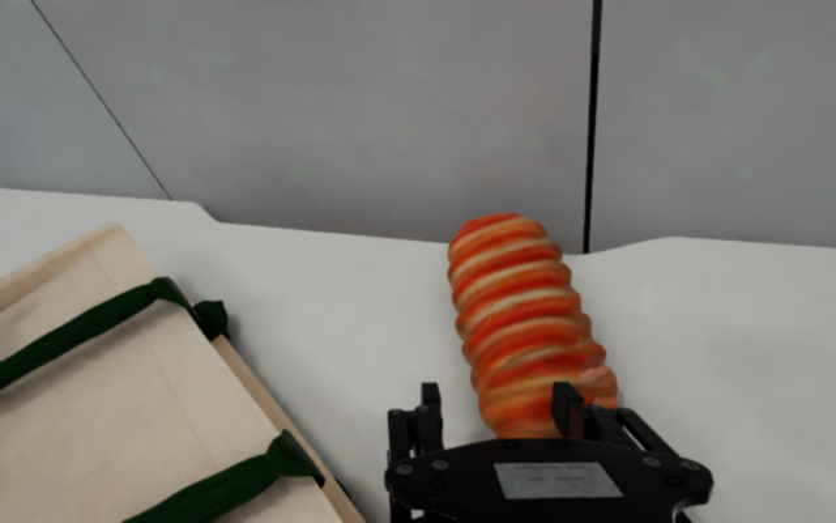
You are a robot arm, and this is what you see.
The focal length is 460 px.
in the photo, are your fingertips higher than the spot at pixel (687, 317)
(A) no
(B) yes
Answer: A
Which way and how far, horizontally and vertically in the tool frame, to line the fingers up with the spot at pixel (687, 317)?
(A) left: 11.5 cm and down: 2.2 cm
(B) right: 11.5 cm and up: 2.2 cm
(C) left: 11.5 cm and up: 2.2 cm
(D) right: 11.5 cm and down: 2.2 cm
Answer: B
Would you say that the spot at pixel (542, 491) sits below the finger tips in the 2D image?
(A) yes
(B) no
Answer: A
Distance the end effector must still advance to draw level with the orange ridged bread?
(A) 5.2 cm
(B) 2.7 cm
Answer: B
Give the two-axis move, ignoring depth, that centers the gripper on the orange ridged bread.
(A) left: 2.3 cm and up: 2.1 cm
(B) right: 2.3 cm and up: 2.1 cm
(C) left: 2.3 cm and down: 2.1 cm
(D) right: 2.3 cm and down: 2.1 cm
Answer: B
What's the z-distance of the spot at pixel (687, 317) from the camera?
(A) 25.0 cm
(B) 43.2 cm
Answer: A
